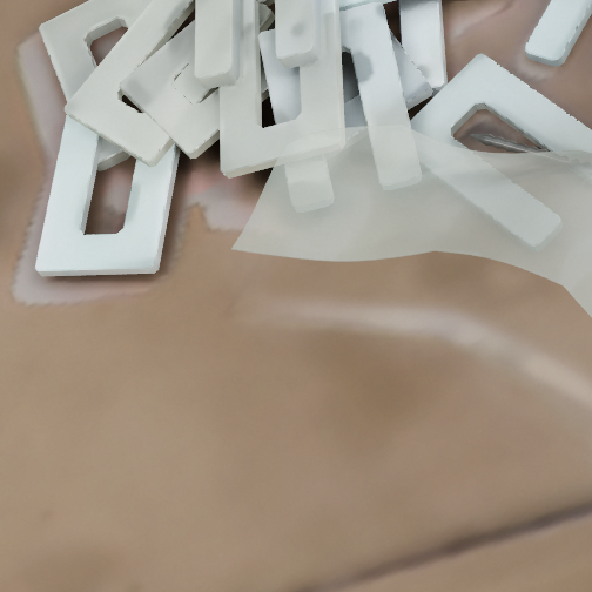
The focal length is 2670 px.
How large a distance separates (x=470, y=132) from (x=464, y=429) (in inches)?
3.19

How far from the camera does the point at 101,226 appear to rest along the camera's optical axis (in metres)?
0.669

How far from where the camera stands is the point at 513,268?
62.7 centimetres

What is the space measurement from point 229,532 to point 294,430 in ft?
0.094

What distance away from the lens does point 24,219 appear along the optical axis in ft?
2.222

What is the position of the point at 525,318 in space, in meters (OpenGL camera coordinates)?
(0.053, -0.005, -0.619)

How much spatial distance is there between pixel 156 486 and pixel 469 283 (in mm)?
87

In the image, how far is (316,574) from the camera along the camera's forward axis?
0.603 m

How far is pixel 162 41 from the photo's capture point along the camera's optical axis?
678mm

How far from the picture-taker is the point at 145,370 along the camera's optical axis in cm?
64.4

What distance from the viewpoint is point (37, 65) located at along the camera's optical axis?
701mm

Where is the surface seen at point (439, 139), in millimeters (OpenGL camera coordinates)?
(35, 38, -647)

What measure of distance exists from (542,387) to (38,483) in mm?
123

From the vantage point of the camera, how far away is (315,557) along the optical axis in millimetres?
605

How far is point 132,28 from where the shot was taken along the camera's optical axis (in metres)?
0.682

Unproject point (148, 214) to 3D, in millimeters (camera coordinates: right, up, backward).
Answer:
(-36, 20, -657)
